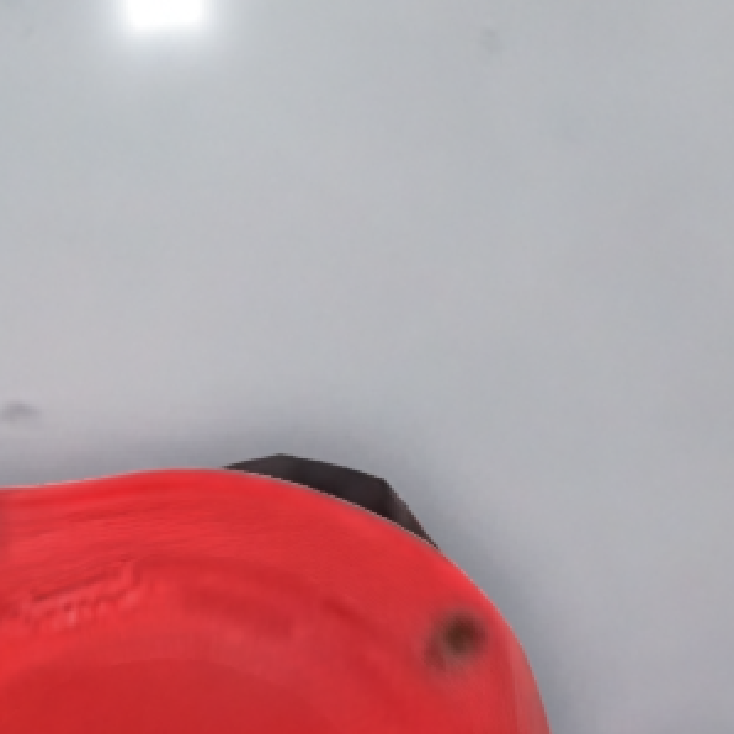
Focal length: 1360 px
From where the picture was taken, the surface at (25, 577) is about 11.2 cm away.
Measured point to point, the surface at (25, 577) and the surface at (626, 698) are 6.7 cm apart.
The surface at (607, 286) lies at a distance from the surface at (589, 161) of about 1.5 cm.
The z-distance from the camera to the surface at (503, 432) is 15.0 cm.
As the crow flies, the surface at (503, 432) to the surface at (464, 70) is 4.3 cm.
